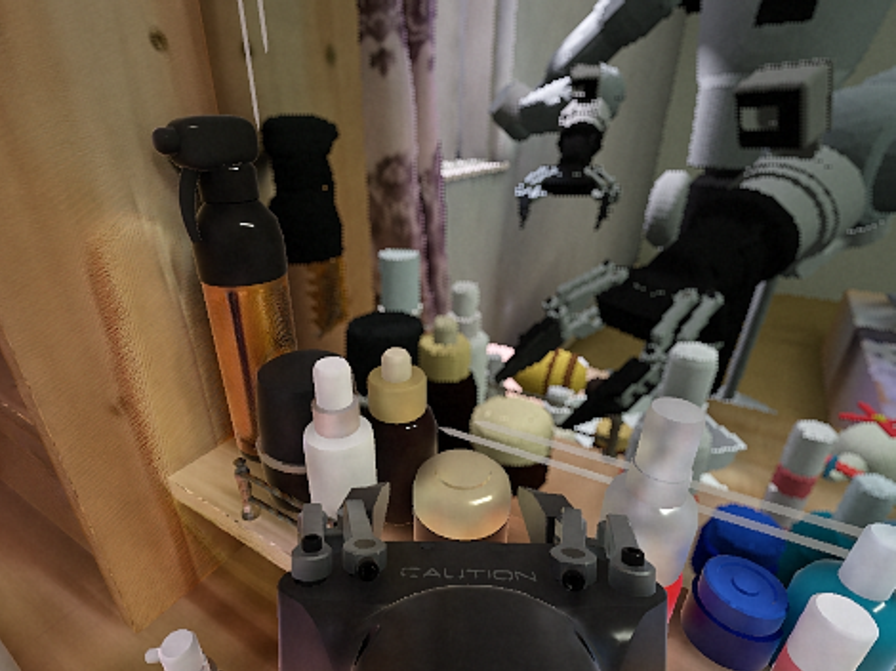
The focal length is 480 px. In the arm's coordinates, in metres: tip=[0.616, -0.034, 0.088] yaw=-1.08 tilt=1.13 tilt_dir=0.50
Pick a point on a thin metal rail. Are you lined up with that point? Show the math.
Thin metal rail: at (241, 475)
Spot straight below the gripper: (451, 518)
Error right in the picture ≈ -0.115 m
Error up in the picture ≈ 0.021 m
Picture right, in the arm's axes = (cos(yaw), sin(yaw)) = (cos(-1.08), sin(-1.08)) = (0.471, -0.882)
Picture up, in the arm's axes = (-sin(yaw), cos(yaw)) = (0.882, 0.471)
Move = error right × picture right + error up × picture up = -0.115 × (0.471, -0.882) + 0.021 × (0.882, 0.471) = (-0.036, 0.111) m
New position = tip + move = (0.616, -0.034) + (-0.036, 0.111) = (0.580, 0.077) m
Distance to move = √((-0.036)² + 0.111²) = 0.117 m
Lined up (within 0.02 m)? 0.117 ≥ 0.02, so no
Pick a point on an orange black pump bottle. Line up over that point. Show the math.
Orange black pump bottle: at (244, 294)
Spot straight below the gripper: (451, 518)
Error right in the picture ≈ -0.116 m
Error up in the picture ≈ 0.069 m
Picture right, in the arm's axes = (cos(yaw), sin(yaw)) = (cos(-1.08), sin(-1.08)) = (0.471, -0.882)
Picture up, in the arm's axes = (-sin(yaw), cos(yaw)) = (0.882, 0.471)
Move = error right × picture right + error up × picture up = -0.116 × (0.471, -0.882) + 0.069 × (0.882, 0.471) = (0.006, 0.135) m
New position = tip + move = (0.616, -0.034) + (0.006, 0.135) = (0.622, 0.101) m
Distance to move = √(0.006² + 0.135²) = 0.135 m
Already lined up (within 0.02 m)? 0.135 ≥ 0.02, so no
